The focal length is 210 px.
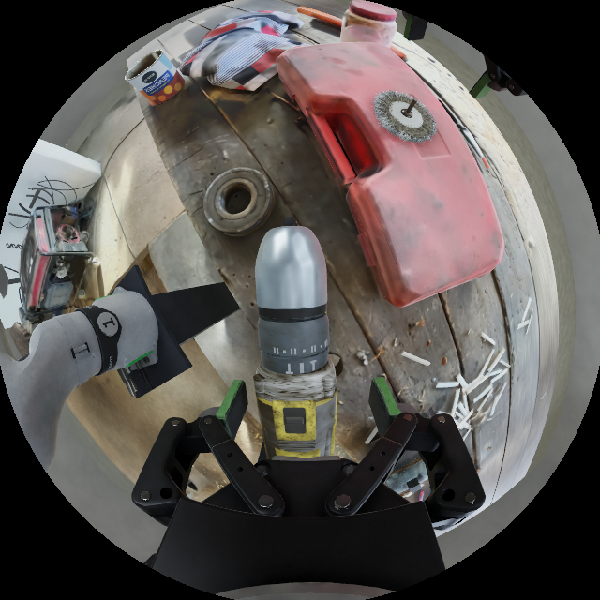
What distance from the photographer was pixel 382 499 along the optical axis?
4.9 cm

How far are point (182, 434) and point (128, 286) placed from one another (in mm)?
409

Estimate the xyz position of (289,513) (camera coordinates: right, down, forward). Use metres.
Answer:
(-0.004, 0.076, 0.048)

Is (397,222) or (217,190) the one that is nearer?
(397,222)

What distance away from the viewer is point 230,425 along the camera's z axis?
0.101 m

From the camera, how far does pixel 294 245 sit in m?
0.104

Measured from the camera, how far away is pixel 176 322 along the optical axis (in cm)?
46.2

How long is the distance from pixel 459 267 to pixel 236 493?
31.6cm

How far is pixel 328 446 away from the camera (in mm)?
120

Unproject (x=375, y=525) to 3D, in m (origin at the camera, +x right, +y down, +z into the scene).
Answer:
(0.013, 0.040, 0.020)

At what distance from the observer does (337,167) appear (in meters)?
0.241

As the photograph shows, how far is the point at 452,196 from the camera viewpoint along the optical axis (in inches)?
8.30

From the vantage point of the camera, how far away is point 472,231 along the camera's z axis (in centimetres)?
21.6

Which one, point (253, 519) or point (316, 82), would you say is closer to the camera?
point (253, 519)

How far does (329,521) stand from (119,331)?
385mm

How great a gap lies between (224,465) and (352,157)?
36.1cm

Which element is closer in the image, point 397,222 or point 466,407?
point 397,222
